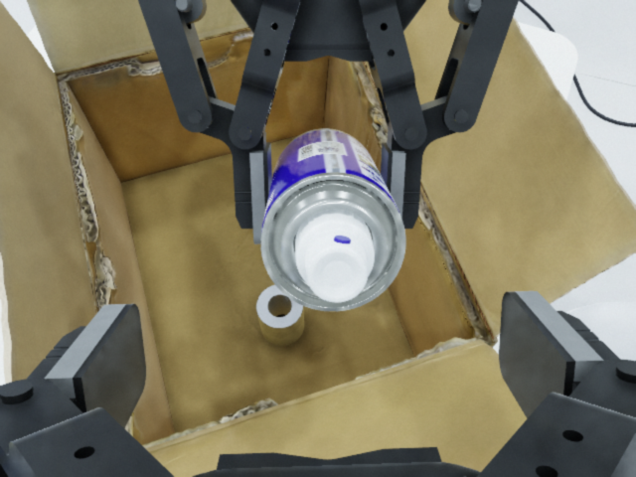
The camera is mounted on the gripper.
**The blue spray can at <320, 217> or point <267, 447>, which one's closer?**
blue spray can at <320, 217>

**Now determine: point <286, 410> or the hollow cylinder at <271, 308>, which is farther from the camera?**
hollow cylinder at <271, 308>

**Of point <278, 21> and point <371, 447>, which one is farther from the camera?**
point <371, 447>

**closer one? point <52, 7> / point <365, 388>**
point <365, 388>

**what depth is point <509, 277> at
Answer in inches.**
14.7

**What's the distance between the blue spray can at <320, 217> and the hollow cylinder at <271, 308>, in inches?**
13.9

